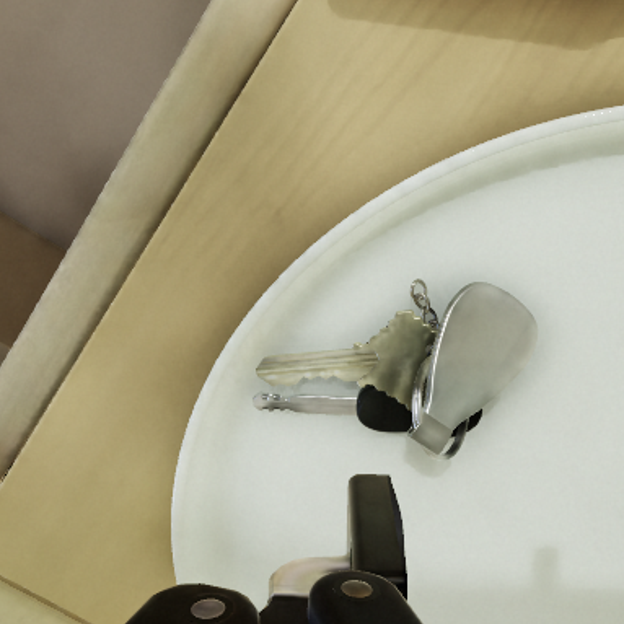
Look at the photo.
In this image, the depth of the keys at <497, 341> is roughly twenty-four centimetres.
Between pixel <587, 176> and pixel <49, 507>, the more distant from the lens is pixel <49, 507>.
From the lens, pixel <235, 263> is about twenty-five centimetres away.
Measured from the camera, pixel <279, 250> is twenty-five centimetres away.
Of pixel <416, 514> and pixel <69, 119>, the one with the larger depth is pixel <69, 119>.
Taking depth into account, the keys at <497, 341> and pixel <49, 507> are fifteen centimetres apart.
The Euclidean distance from pixel <279, 250> to pixel <69, 119> measures twenty-one centimetres.
Pixel <336, 354> is at a depth of twenty-five centimetres.
